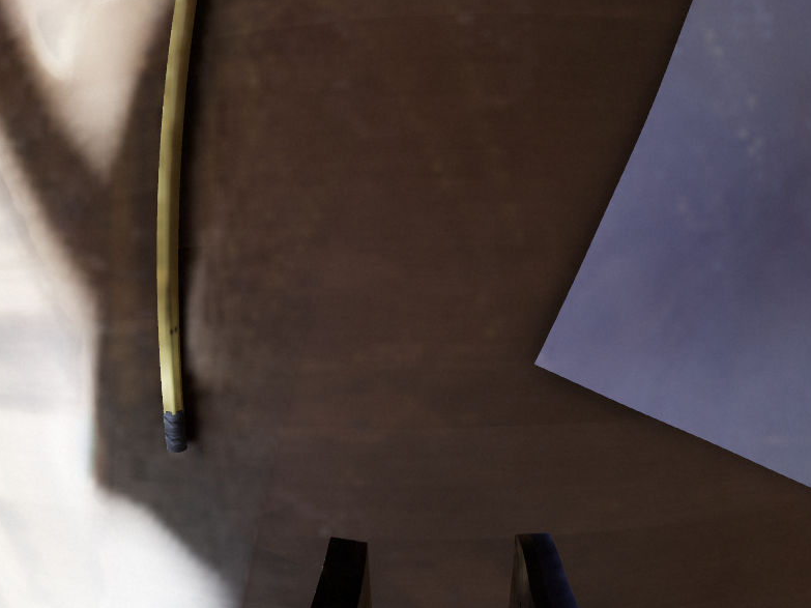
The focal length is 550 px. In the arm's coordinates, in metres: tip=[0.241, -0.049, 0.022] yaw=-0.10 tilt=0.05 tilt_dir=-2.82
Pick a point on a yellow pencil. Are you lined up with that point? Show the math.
Yellow pencil: at (166, 213)
Where the gripper would land: (445, 440)
Error right in the picture ≈ -0.086 m
Error up in the picture ≈ 0.072 m
Picture right, in the arm's axes = (cos(yaw), sin(yaw)) = (cos(-0.10), sin(-0.10)) = (0.995, -0.100)
Picture up, in the arm's axes = (-sin(yaw), cos(yaw)) = (0.100, 0.995)
Move = error right × picture right + error up × picture up = -0.086 × (0.995, -0.100) + 0.072 × (0.100, 0.995) = (-0.078, 0.080) m
New position = tip + move = (0.241, -0.049) + (-0.078, 0.080) = (0.163, 0.031) m
Length of the move = √((-0.078)² + 0.080²) = 0.112 m
Lined up (within 0.02 m)? 0.112 ≥ 0.02, so no
